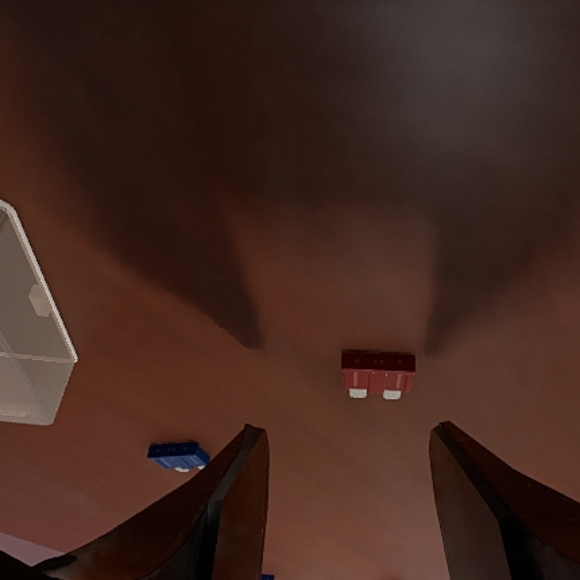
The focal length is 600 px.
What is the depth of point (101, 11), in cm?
8.8
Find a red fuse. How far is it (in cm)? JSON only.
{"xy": [371, 370], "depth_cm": 15.6}
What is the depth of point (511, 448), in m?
0.202
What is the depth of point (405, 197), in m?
0.114
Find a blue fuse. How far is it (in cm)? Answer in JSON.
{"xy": [166, 456], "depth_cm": 21.3}
